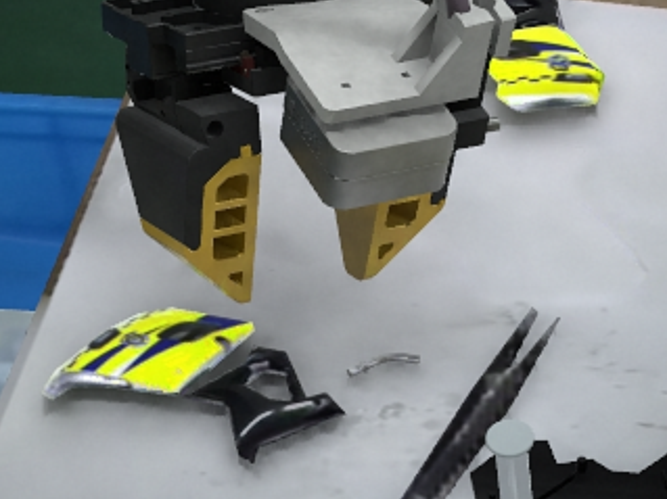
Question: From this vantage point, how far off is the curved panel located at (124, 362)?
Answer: 1071 mm

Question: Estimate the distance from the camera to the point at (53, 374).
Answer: 1073 mm

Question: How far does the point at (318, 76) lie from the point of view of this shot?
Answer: 953 mm

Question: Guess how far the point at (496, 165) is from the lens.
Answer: 1175 mm

